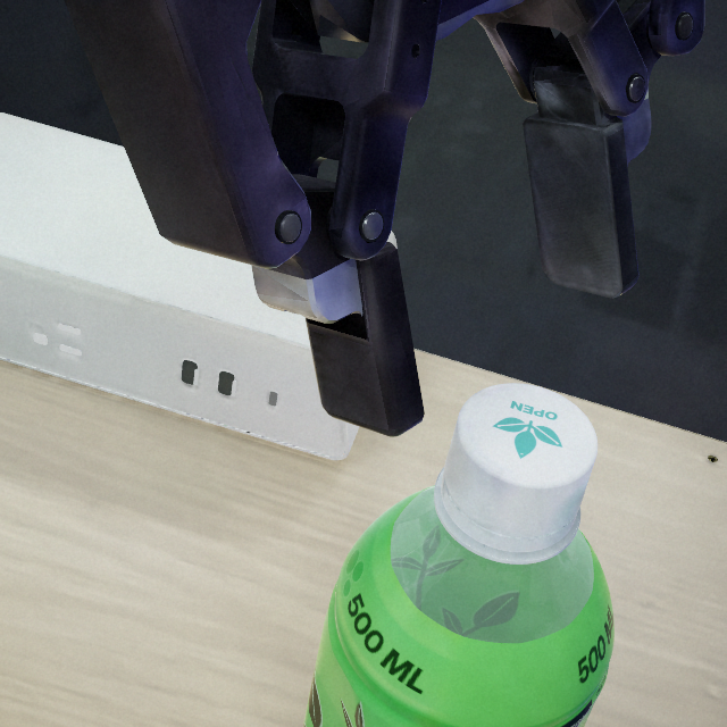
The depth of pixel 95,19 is 262 mm.
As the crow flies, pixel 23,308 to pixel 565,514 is 306 mm.
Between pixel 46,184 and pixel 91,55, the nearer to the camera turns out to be pixel 91,55.
